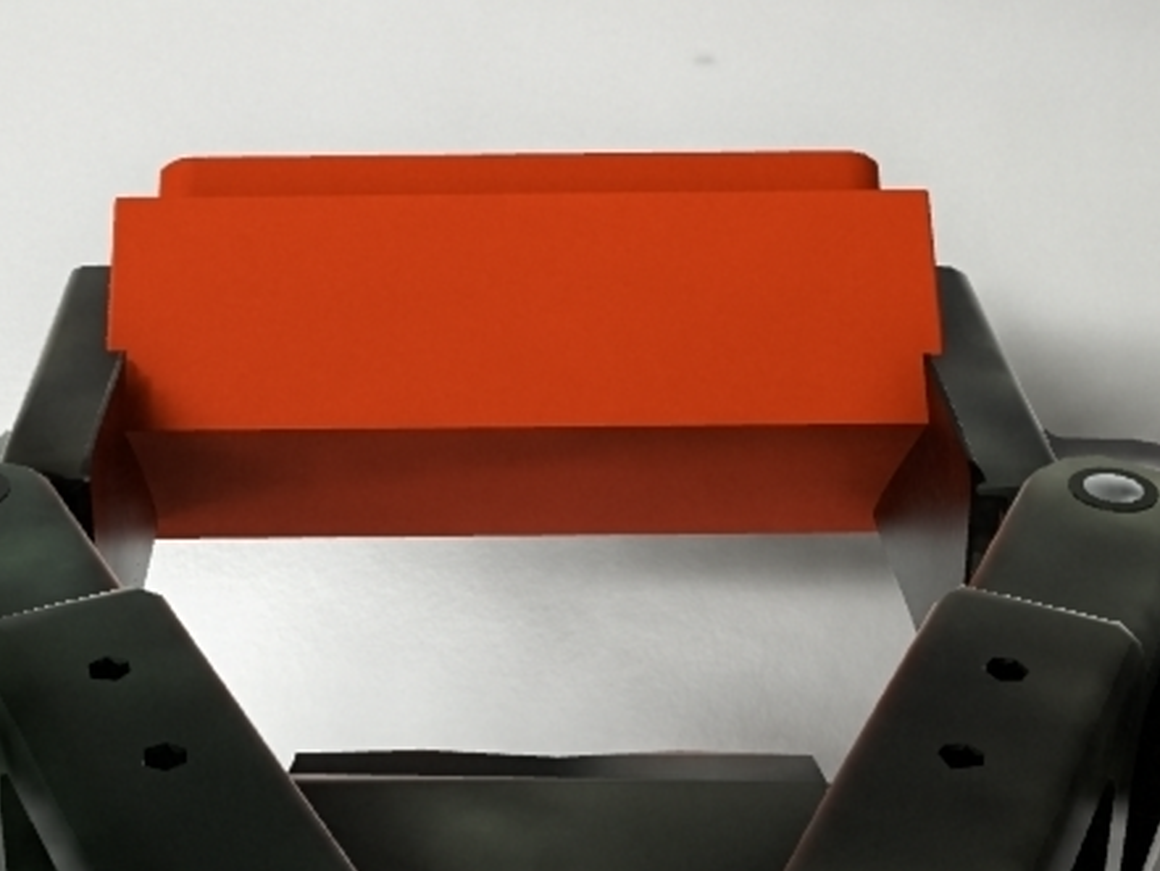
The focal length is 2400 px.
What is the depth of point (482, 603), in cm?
26.0
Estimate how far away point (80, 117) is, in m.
0.283
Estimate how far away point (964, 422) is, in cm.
17.3
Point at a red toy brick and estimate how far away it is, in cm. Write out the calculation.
Pixel: (409, 298)
Endpoints: (107, 348), (944, 340)
Apparent size = √((944 - 107)² + (348 - 340)²) = 837 px
Physical size ≈ 6.4 cm
Distance = focal length × physical size / apparent size = 2400 × 6.4 / 837 = 18.4 cm
